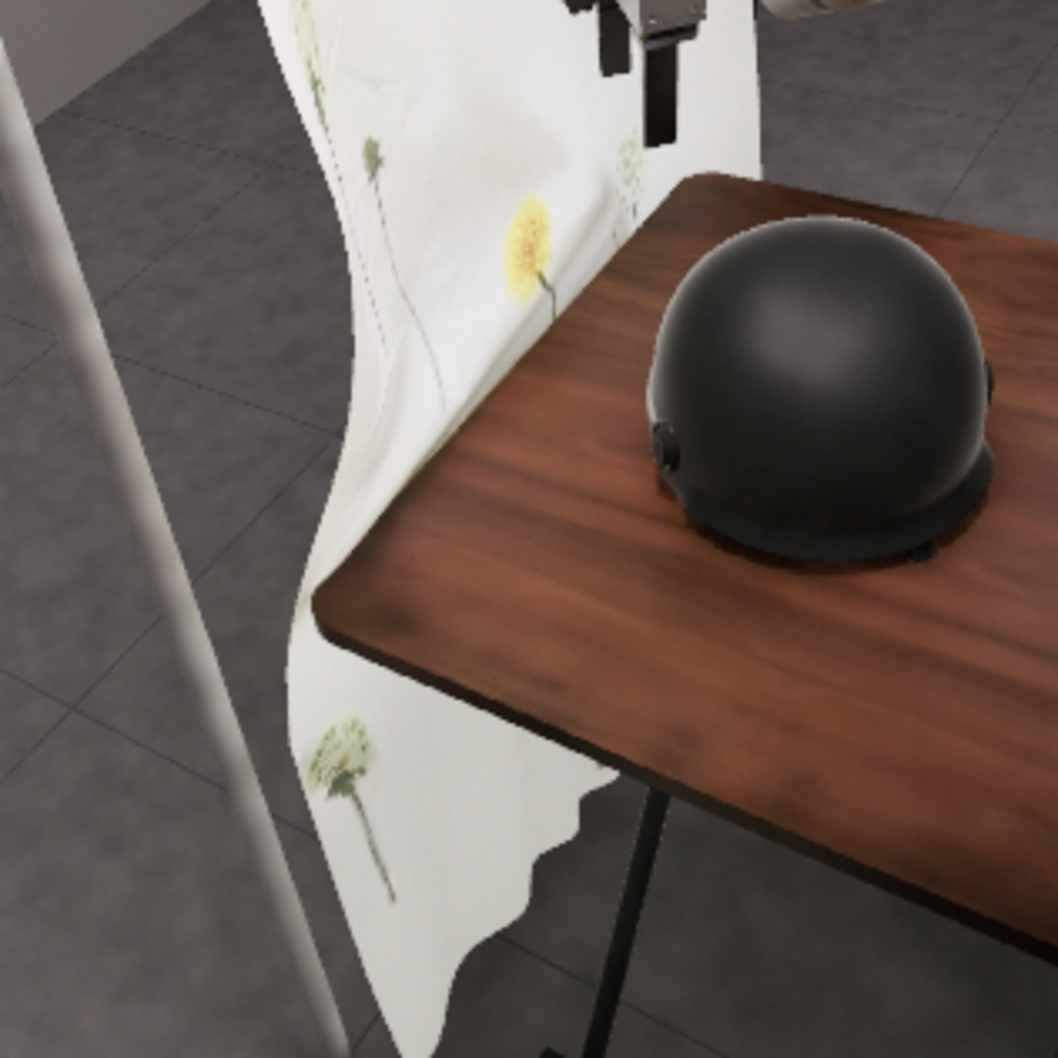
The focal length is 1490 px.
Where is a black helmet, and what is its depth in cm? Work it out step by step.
Pixel: (821, 323)
Endpoints: (646, 390), (993, 390)
Apparent size = 993 - 646 = 347 px
Actual size ≈ 22.1 cm
Distance from the camera = focal length × actual size / apparent size = 1490 × 22.1 / 347 = 94.9 cm
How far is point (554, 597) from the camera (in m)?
0.99
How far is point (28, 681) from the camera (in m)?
2.01
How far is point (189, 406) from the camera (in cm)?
239.7
